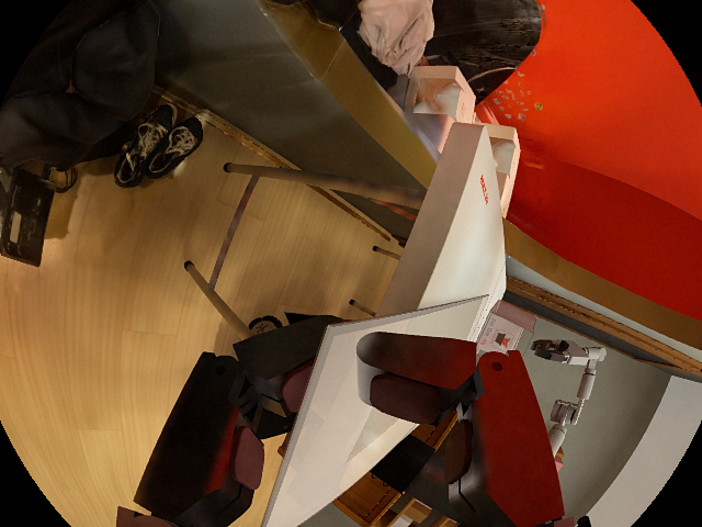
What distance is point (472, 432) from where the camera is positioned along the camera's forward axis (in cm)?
7.1

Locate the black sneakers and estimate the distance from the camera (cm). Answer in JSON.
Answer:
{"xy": [135, 155], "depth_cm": 43.0}

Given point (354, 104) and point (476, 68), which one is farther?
point (476, 68)

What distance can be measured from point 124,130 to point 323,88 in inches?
17.66

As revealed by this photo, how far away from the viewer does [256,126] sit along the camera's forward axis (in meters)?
0.614

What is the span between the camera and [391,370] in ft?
0.321

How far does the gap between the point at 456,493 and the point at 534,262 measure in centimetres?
97.3

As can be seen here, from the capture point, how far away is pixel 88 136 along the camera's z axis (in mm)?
263

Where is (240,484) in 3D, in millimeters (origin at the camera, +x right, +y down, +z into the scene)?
(-41, 82, 68)

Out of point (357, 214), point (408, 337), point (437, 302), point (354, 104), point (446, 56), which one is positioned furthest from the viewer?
point (357, 214)

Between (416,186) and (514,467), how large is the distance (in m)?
0.620

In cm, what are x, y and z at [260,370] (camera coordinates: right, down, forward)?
(-3.7, 4.4, 9.8)

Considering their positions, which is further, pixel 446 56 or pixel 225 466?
pixel 446 56

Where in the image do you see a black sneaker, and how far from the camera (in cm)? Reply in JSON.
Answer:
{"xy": [188, 141], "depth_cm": 52.0}

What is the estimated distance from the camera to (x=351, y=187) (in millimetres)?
385

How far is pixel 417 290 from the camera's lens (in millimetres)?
201

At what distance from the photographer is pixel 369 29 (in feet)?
1.445

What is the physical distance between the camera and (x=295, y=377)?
0.325 feet

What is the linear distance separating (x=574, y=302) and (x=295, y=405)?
130.1 centimetres
